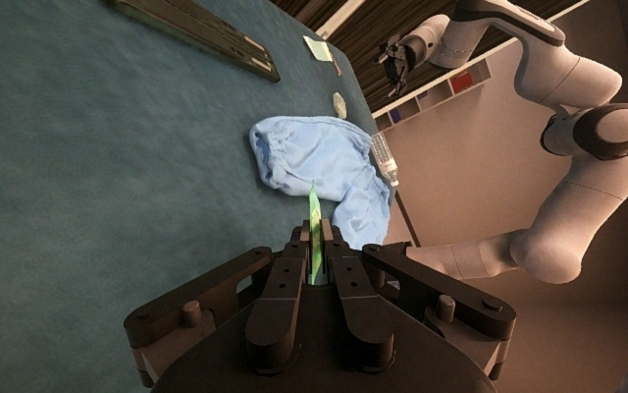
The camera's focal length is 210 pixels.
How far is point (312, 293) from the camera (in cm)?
7.7
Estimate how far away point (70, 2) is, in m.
0.18
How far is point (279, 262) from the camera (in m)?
0.09
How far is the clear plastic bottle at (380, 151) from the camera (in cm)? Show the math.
Real size ≈ 20.6 cm
Edge pixels: (374, 134), (393, 181)
Apparent size = √((393 − 374)² + (181 − 134)²) = 51 px
Distance from the camera = focal length × real size ÷ apparent size = 210 × 20.6 ÷ 51 = 84.8 cm
